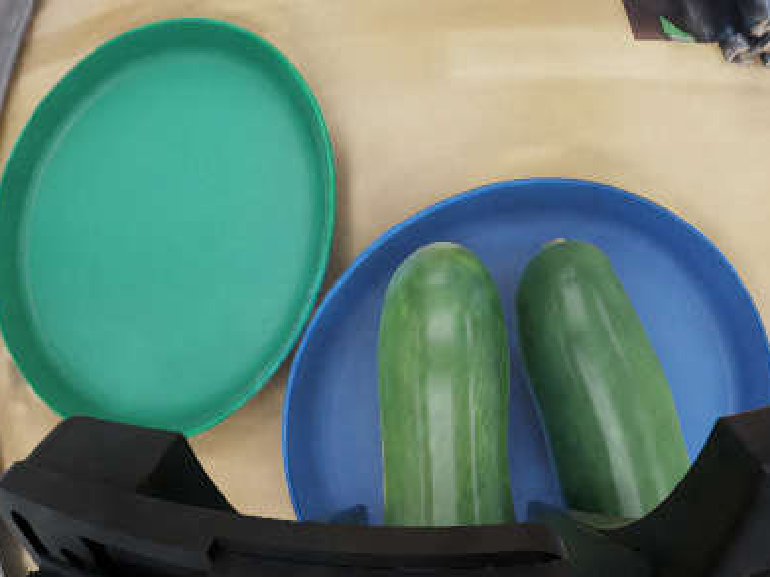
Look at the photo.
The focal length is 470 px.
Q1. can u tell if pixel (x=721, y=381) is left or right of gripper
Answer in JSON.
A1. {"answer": "right"}

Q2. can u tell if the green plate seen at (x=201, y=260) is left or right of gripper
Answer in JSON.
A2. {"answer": "left"}

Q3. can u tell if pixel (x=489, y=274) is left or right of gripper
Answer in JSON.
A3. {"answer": "right"}

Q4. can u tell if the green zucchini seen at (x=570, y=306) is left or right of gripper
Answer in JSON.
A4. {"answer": "right"}

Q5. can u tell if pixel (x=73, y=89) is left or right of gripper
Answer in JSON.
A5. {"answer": "left"}

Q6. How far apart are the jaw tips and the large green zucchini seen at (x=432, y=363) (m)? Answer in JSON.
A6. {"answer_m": 0.057}

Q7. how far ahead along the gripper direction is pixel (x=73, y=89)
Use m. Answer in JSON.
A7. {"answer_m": 0.092}

